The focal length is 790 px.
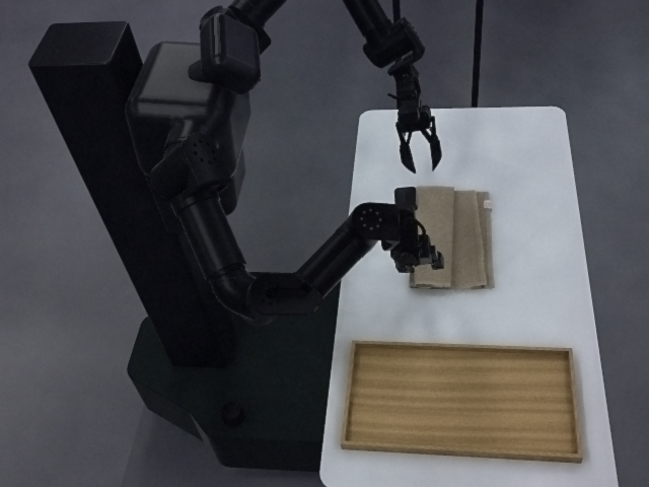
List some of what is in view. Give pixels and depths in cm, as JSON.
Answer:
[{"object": "wooden tray wall", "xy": [456, 348], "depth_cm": 178.9}]

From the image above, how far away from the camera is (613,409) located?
8.292ft

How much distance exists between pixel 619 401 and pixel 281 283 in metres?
1.553

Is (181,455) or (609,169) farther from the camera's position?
(609,169)

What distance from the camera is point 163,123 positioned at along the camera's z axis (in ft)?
5.236

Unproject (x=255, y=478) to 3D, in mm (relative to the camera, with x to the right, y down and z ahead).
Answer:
(-219, 741, 2498)

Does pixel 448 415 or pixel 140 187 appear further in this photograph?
pixel 140 187

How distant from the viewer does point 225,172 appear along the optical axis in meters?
1.525

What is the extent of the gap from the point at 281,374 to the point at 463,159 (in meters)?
0.829

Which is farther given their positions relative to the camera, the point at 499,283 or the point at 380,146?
the point at 380,146

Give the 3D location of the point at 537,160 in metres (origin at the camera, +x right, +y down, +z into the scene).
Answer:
(0.586, -0.227, 2.171)

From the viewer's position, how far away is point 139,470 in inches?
100.68

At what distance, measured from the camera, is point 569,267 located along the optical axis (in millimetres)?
1924

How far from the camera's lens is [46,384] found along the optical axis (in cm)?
281.4

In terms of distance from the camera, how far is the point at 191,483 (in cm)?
250.9

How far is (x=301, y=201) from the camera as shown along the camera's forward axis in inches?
129.14

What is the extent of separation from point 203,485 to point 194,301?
2.283ft

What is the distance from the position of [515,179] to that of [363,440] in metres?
0.864
